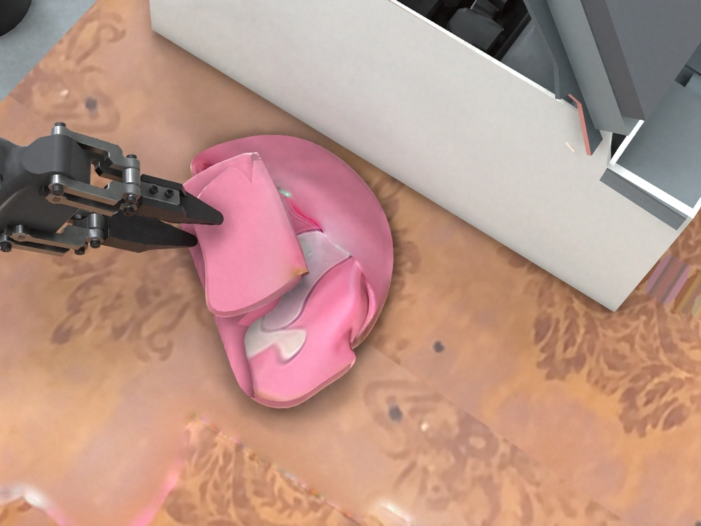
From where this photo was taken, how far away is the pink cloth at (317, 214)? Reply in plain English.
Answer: 85.6 centimeters from the camera.
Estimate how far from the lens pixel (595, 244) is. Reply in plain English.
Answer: Its depth is about 81.9 centimeters.
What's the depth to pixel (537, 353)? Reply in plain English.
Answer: About 86.6 centimeters from the camera.
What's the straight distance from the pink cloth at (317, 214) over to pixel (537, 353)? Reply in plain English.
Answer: Approximately 17.1 centimeters.
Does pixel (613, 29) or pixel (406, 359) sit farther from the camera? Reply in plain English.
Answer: Pixel (406, 359), by depth.
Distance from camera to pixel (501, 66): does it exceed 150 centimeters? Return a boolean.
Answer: False
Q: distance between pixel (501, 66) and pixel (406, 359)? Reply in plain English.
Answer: 22.3 centimeters or so.
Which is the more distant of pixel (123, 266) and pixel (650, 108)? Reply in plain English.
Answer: Pixel (123, 266) is the farther one.
